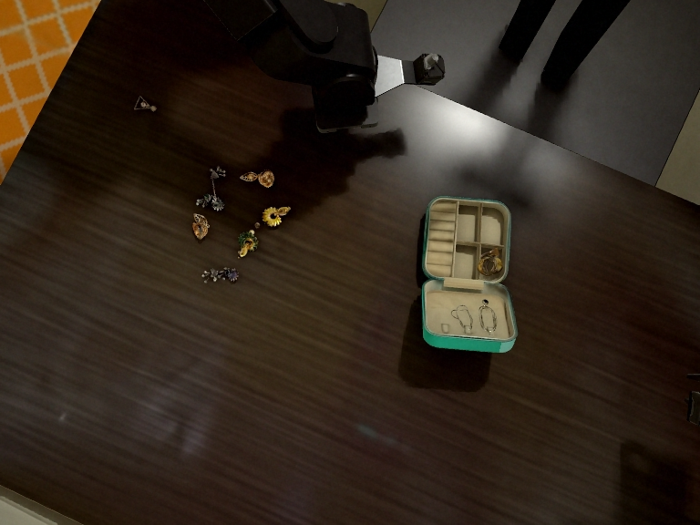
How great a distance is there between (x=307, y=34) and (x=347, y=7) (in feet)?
0.238

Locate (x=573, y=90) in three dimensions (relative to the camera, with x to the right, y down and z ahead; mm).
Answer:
(421, -323, 1452)

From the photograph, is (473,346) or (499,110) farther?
(499,110)

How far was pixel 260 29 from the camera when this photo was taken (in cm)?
68.5

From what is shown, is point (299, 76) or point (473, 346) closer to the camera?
point (299, 76)

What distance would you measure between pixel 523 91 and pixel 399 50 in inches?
9.68

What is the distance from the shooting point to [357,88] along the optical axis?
28.89 inches

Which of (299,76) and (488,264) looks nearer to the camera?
(299,76)

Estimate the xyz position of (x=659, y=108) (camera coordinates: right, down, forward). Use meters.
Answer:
(0.580, -0.288, 1.448)

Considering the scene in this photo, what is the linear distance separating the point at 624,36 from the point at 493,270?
31.29 inches

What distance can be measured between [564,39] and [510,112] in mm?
176

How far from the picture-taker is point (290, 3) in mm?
646

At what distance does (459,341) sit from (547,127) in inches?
30.16

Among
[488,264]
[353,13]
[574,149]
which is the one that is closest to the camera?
[353,13]

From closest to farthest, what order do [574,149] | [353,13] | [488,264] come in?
[353,13], [488,264], [574,149]

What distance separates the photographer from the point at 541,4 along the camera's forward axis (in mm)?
1246

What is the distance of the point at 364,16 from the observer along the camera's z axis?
2.354ft

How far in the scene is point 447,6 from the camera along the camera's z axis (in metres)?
1.473

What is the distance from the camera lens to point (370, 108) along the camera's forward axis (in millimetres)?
806

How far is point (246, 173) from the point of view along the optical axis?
921 mm

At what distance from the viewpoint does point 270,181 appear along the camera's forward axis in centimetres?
91.9

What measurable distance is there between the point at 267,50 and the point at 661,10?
1073 mm

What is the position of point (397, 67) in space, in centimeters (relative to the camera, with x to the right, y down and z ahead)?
(5.0, -20.4, 80.8)
